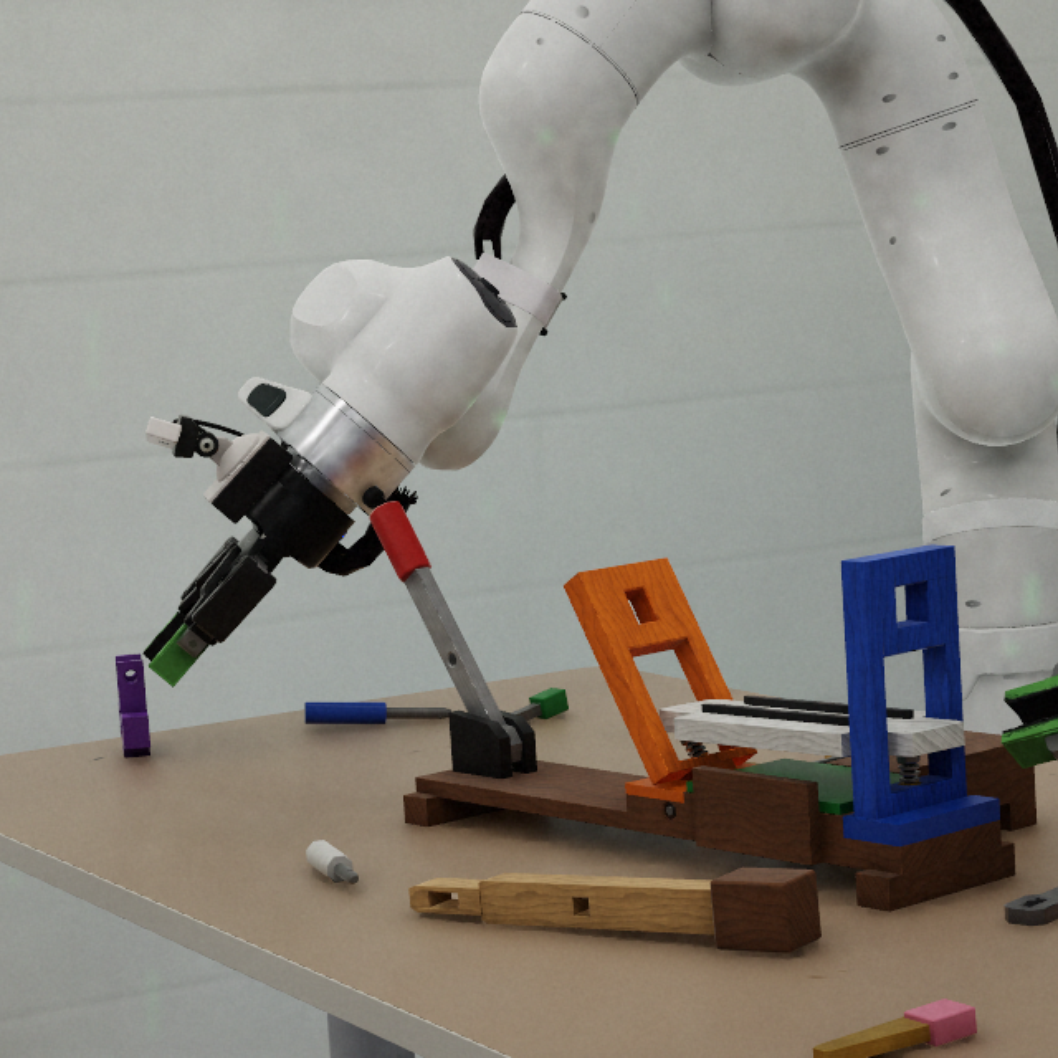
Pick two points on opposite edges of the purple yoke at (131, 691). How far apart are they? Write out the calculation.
True size ≈ 7.4 cm
Edge pixels: (128, 654), (137, 757)
Size in the image = √((137 - 128)² + (757 - 654)²) = 103 px
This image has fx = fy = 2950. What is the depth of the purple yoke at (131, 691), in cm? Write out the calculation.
Depth = focal length · true size / size in the image = 2950 · 7.4 / 103 = 211.9 cm
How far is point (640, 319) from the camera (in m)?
3.570
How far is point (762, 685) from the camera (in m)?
3.686
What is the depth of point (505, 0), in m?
3.457
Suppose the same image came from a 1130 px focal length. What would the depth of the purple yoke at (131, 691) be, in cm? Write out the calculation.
Depth = focal length · true size / size in the image = 1130 · 7.4 / 103 = 81.2 cm
